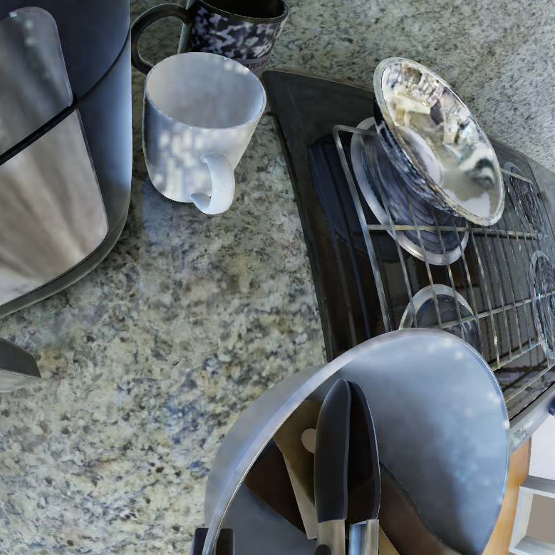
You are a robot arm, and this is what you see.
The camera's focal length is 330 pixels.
I'd like the distance from the camera to the shiny steel wide bowl at 449,137. I need it in millimetres.

429

What distance separates the white mug at 197,94 from the metal wire rack at 359,207 in millimetres?

200

Find the real distance, not the image one, between the surface at 115,360 and the surface at 412,66. I need it in millimetres.

506

Say which is more distant from the camera: the metal wire rack at 359,207 or the white mug at 197,94.

metal wire rack

